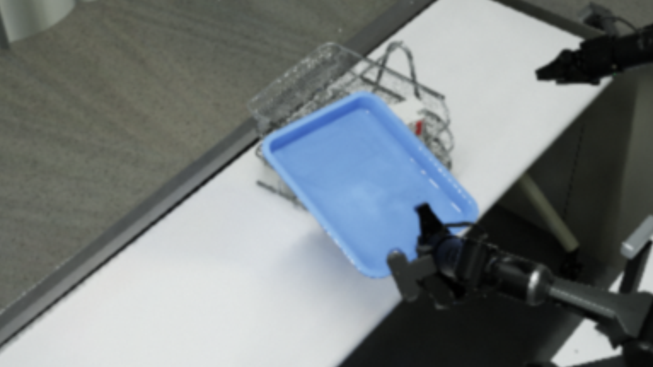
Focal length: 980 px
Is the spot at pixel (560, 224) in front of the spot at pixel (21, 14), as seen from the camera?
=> no
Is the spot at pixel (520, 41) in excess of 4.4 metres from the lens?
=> no
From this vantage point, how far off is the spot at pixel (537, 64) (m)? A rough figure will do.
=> 2.3
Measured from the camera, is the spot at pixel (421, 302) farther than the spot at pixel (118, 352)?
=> yes
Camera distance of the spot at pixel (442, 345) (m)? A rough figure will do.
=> 2.7
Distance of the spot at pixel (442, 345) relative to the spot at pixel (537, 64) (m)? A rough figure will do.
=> 0.8
